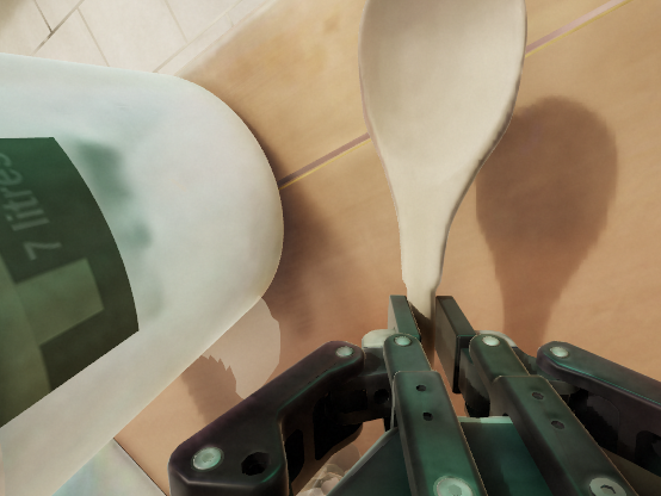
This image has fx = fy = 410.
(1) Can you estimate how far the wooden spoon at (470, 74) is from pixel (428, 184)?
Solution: Approximately 39 mm.
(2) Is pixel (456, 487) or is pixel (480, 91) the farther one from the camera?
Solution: Pixel (480, 91).
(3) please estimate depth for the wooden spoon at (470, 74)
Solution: Approximately 133 mm.
